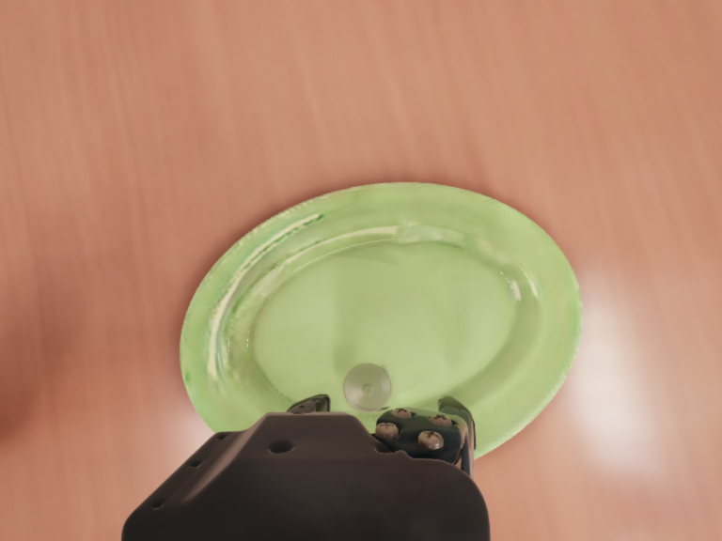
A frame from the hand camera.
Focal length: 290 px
Prompt: Which sits closer to the camera, the point at 459,105 or the suction cup at 371,379, in this frame?
Response: The suction cup at 371,379, I think.

Prompt: Estimate the distance from the camera to the point at 154,29.
Response: I'd say 18.9 centimeters.

Prompt: What distance is the point at 663,259 from the camera at?
Response: Looks like 19.1 centimeters.

Prompt: Can you tell if the point at 629,163 is more than 10 centimeters away from the camera?
Response: Yes

Prompt: Estimate the distance from the camera to the point at 414,177.
Response: 18.8 centimeters from the camera.

Prompt: depth from camera for the point at 325,338
Response: Close to 17.1 centimeters.

Prompt: Give the depth of the point at 50,65 relative to the camera.
Response: 18.3 centimeters, roughly.

Prompt: Not the pixel distance, the real one: how far is the point at 325,338 from the point at 414,177?
Response: Around 11.4 centimeters.

